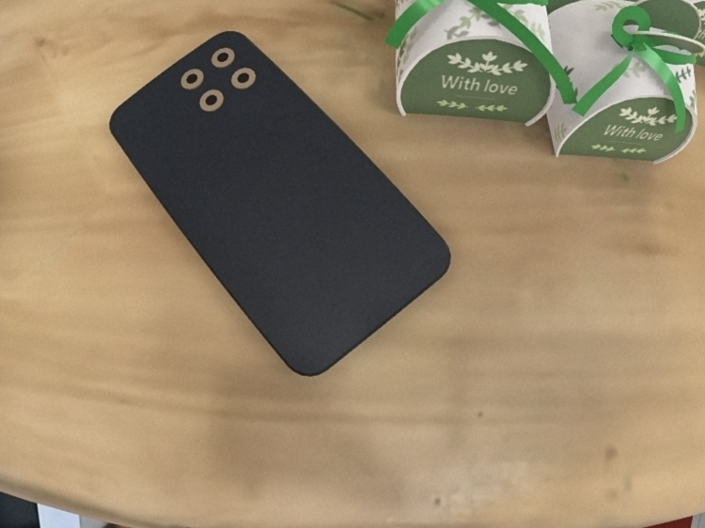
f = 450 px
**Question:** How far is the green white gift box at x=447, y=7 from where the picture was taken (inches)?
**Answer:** 6.1 in

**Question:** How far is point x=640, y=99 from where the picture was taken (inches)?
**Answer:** 6.2 in

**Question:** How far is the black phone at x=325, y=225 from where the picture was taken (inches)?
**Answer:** 7.7 in

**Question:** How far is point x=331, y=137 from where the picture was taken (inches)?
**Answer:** 8.0 in

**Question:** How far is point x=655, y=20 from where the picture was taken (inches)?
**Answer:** 5.6 in

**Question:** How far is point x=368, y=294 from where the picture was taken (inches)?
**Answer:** 7.5 in

